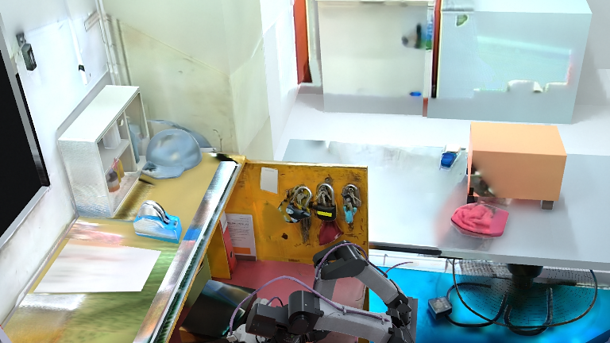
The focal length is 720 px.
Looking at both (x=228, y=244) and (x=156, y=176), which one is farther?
(x=228, y=244)

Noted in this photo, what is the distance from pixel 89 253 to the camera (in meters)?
1.991

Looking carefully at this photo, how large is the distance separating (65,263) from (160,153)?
49.2 cm

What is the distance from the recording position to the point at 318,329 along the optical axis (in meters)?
1.633

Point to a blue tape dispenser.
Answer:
(151,223)

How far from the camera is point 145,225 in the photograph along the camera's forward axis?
2.016m

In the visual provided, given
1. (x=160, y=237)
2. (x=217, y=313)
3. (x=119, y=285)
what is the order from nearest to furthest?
(x=119, y=285)
(x=160, y=237)
(x=217, y=313)

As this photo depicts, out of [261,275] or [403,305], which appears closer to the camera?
[403,305]

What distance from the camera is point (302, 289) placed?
2463 millimetres

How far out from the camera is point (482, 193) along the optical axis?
2.668m

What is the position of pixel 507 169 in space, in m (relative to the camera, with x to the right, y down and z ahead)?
(0.729, -0.007, 2.590)

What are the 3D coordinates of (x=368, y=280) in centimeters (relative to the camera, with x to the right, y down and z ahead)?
(18.5, 32.1, 211.7)

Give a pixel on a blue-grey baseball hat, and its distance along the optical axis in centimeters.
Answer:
(179,156), 229.1 centimeters

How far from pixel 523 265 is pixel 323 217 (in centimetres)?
125.3

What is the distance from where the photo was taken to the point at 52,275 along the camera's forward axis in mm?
1924

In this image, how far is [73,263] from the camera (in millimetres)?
1960

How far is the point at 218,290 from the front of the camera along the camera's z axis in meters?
2.248

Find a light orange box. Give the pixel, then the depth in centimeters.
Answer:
(532,159), 254.9 centimeters

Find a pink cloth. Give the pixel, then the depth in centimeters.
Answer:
(470, 222), 259.6 centimeters

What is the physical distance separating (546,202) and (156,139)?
1.432m

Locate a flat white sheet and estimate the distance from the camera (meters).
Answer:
[124,271], 1.923 meters

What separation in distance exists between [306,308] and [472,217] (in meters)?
1.186

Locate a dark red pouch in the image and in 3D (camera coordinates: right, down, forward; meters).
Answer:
(325, 233), at (0.069, 0.208, 2.438)
